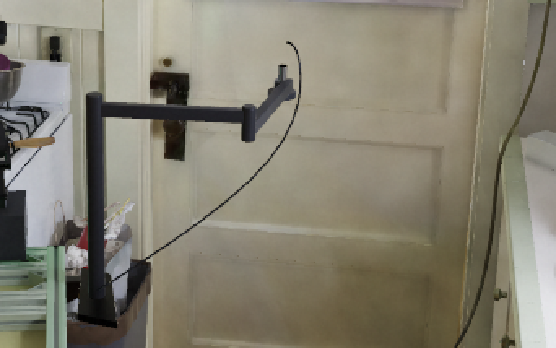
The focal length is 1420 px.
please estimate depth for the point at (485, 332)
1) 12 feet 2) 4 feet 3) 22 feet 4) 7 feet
1) 12 feet

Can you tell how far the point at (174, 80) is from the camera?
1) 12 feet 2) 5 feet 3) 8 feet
1) 12 feet

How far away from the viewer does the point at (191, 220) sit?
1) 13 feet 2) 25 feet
1) 13 feet

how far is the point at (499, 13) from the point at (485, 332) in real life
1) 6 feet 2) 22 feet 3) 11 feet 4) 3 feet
4) 3 feet

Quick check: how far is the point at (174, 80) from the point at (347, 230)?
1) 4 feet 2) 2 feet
2) 2 feet

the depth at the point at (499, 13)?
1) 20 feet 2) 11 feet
2) 11 feet

